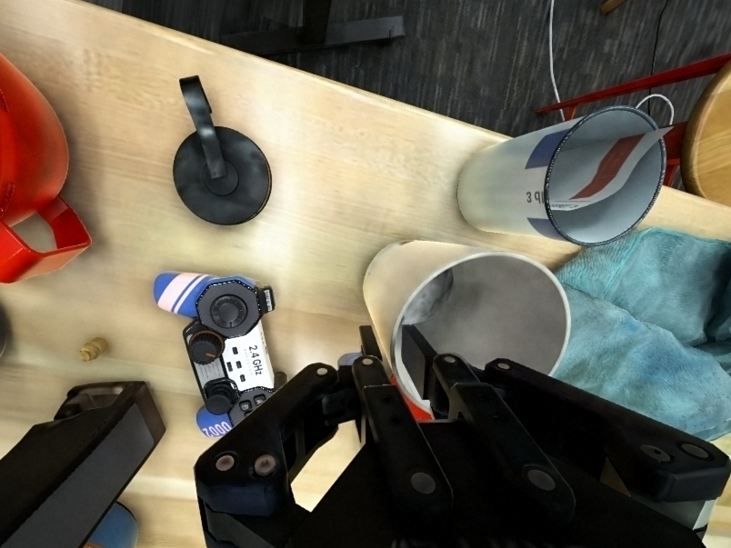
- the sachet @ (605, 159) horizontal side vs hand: Right
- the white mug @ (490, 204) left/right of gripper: Right
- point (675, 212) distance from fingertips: 0.323 m
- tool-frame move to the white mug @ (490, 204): 0.084 m right, 0.071 m up, 0.071 m forward
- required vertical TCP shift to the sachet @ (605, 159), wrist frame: 0.098 m up
